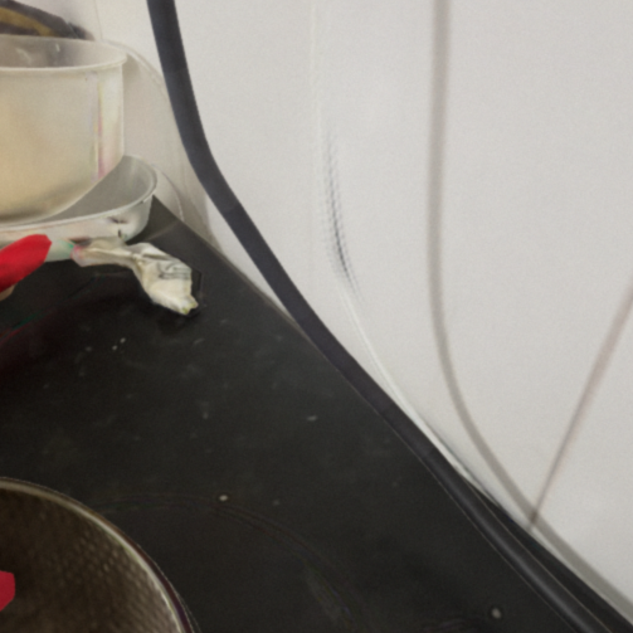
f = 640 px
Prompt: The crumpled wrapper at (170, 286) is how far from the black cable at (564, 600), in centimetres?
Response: 38.4 centimetres.

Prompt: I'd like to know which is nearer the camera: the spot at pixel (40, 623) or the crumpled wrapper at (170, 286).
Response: The spot at pixel (40, 623).

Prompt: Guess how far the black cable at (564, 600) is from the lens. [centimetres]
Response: 31.1 centimetres.

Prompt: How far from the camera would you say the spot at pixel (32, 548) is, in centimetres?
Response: 29.1 centimetres.

